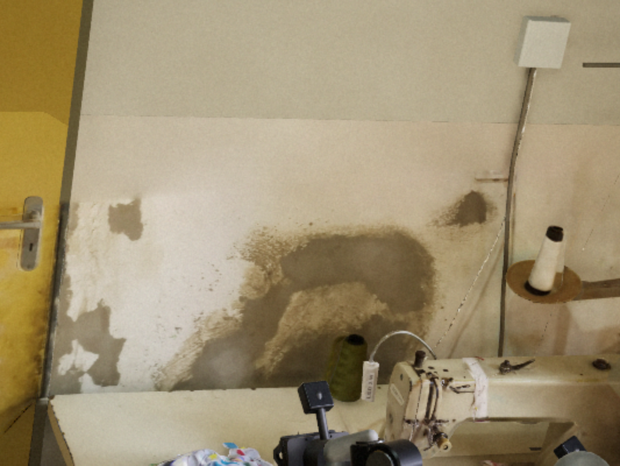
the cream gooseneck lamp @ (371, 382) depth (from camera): 2.72 m
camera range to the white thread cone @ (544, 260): 2.92 m
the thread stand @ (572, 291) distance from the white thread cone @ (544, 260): 0.08 m
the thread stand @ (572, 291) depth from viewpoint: 2.95 m
